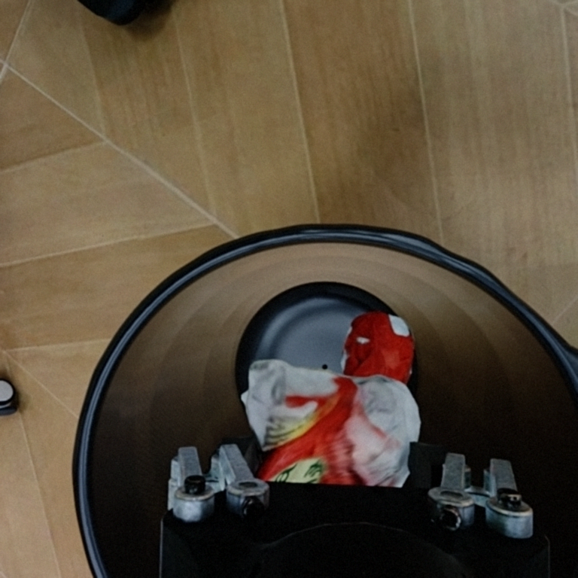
The depth of the spot at <410, 399> is 208 mm.
The depth of the spot at <7, 228> is 693 mm.
The depth of the spot at <419, 62> is 486 mm.
The depth of the spot at <232, 493> is 110 mm.
The depth of the spot at <28, 14> is 622 mm.
The depth of the spot at <348, 117> is 517 mm.
The range from the camera to the spot at <150, 187> is 608 mm.
